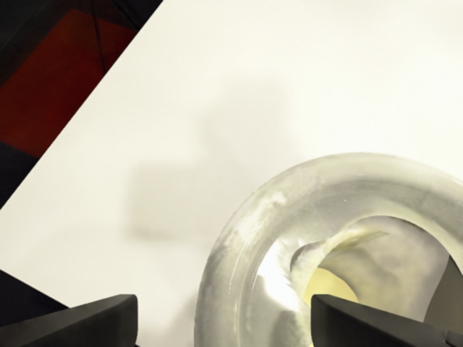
On the wrist cam picture, the surface at (302, 263) is away from where the fingers aim, vertically, by 0.4 cm up.
The gripper's remaining advance to be level with the surface at (267, 238) is 2.5 cm.
Right now, the surface at (175, 90) is 32.5 cm from the gripper tips.
